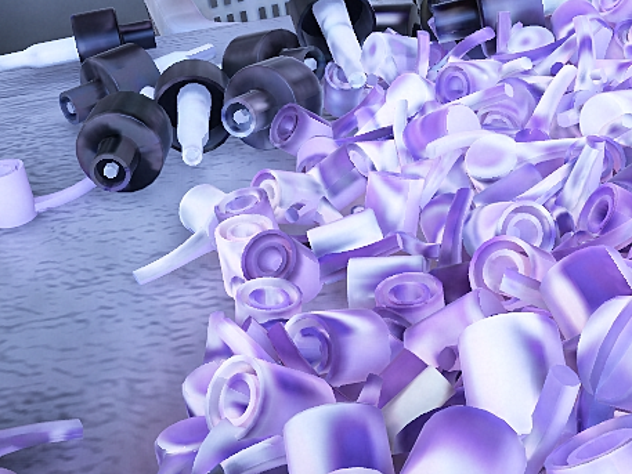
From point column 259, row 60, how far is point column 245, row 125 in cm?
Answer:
4.2
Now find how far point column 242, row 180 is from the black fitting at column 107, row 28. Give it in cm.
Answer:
14.3
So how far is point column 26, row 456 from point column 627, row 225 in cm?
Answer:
14.4
